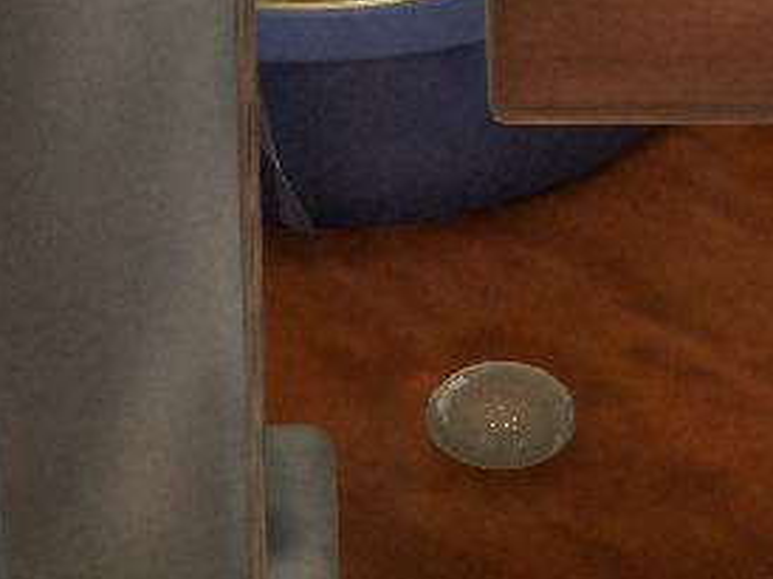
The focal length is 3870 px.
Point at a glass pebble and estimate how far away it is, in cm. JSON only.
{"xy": [543, 422], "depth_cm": 46.3}
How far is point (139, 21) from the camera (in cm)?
21.7
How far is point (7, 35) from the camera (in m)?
0.22
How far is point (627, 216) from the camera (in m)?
0.52
